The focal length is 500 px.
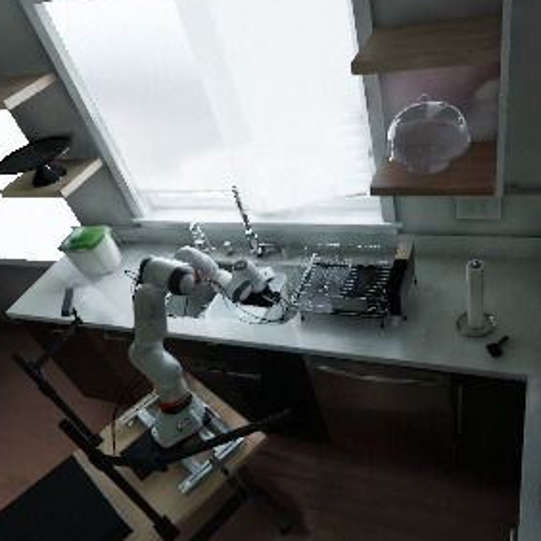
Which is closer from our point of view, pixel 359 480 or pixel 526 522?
pixel 526 522

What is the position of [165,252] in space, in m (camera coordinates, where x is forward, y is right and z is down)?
(2.834, -0.562, -0.083)

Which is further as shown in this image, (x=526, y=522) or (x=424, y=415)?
(x=424, y=415)

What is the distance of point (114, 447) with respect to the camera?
199.9cm

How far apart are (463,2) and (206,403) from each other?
1.74 m

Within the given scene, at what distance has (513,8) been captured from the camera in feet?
4.17

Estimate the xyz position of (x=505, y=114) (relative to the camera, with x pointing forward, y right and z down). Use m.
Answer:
(1.435, 0.677, -0.443)

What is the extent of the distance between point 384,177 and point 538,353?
2.699 ft

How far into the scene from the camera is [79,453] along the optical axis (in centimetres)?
210.6

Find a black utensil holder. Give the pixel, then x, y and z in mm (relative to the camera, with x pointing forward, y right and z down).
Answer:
(399, 275), at (2045, 536, 28)

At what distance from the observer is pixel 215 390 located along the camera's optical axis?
254.9 cm

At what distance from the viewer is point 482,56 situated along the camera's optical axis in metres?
1.37

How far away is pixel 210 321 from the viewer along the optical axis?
2.28 metres

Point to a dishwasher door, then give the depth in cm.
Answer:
[396,415], 208.5 cm

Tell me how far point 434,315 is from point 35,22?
2.03m

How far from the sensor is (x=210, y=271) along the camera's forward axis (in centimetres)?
189.0

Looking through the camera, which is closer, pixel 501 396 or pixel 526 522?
pixel 526 522

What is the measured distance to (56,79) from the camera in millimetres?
2438

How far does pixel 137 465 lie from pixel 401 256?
1.22 meters
